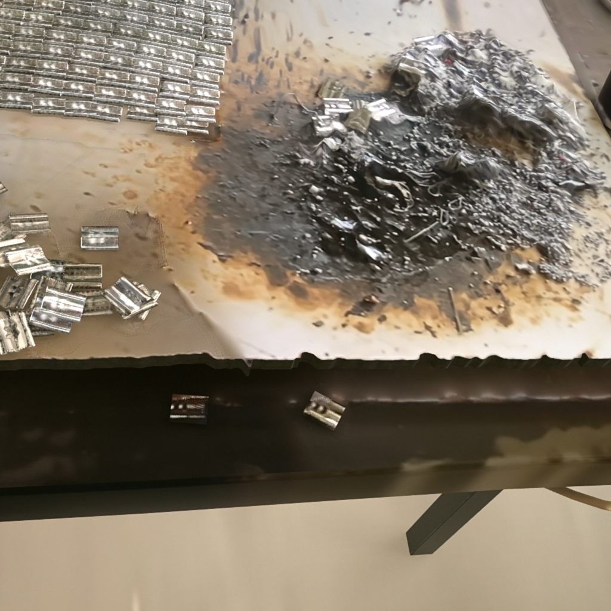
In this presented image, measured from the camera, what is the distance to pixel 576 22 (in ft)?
2.021

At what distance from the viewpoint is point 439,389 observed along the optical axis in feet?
1.255

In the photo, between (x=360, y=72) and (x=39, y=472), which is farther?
(x=360, y=72)

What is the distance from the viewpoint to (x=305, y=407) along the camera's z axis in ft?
1.188

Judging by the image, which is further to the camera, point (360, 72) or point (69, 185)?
point (360, 72)

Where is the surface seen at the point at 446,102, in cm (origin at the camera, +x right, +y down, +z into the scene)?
(9.1, -13.1, 46.9)

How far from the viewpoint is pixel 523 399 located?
389mm

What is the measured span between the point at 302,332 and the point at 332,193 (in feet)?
0.317

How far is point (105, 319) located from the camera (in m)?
0.339

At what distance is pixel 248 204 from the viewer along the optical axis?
396mm

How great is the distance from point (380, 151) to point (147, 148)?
0.137 meters

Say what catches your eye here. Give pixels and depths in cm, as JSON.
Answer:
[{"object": "silver clip", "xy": [21, 227], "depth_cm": 35.3}, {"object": "metal clip", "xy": [28, 49], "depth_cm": 43.2}]

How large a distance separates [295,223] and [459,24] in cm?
24.4

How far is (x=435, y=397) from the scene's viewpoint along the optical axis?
1.245 ft

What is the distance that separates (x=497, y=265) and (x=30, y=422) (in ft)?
0.832

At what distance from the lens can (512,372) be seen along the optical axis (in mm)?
397

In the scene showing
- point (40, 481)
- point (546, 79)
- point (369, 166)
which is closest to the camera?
point (40, 481)

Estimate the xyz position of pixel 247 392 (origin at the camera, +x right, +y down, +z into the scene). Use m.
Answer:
(-0.029, 0.043, 0.361)
